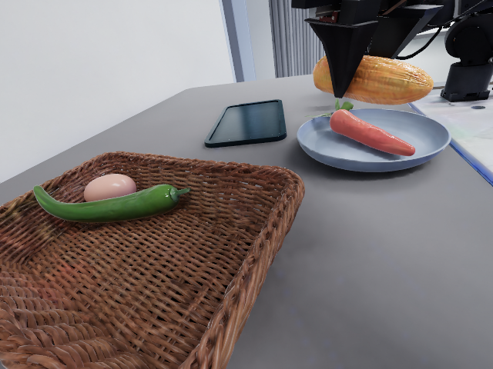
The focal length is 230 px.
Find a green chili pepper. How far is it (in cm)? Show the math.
Position in the image: (127, 208)
Endpoints: (39, 204), (178, 203)
Span in the image = sqrt((178 - 39)^2 + (204 - 203)^2) = 139 px
True span: about 14.2 cm
Depth = focal length * true span / span in the image = 230 * 14.2 / 139 = 23.5 cm
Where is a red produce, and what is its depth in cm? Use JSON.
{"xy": [393, 144], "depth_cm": 29.5}
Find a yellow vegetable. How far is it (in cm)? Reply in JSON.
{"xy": [408, 78], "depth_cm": 19.8}
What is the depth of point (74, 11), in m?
0.580
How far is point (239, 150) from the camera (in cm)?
41.1
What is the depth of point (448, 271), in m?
0.173
